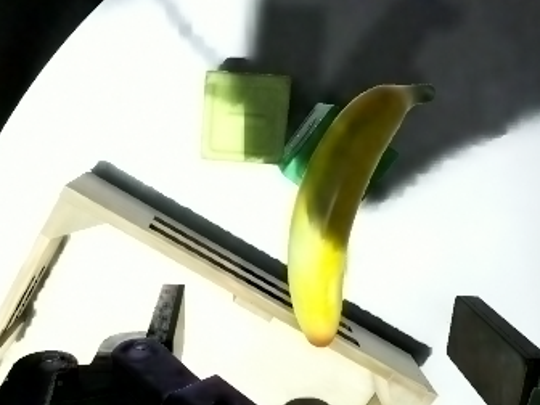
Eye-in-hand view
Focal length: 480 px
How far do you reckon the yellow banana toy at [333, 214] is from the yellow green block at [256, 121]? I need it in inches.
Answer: About 3.0 in
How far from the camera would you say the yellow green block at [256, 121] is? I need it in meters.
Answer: About 0.296 m
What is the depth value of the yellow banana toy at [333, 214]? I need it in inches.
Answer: About 10.8 in
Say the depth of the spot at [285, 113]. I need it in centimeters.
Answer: About 29.7 cm
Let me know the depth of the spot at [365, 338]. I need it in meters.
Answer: About 0.375 m
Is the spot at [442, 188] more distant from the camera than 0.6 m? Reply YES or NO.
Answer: NO
